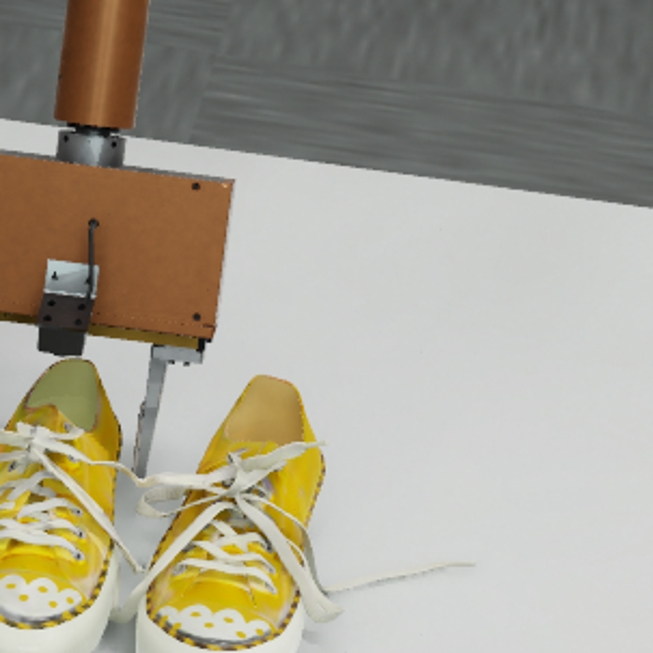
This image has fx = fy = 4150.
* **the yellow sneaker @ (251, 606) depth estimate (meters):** 2.09
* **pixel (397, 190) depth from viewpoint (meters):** 2.58
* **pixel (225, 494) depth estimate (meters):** 2.14
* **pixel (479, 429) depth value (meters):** 2.35
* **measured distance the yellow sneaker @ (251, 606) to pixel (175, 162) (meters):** 0.55
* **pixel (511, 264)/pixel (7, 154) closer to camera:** pixel (7, 154)
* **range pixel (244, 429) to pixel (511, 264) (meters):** 0.31
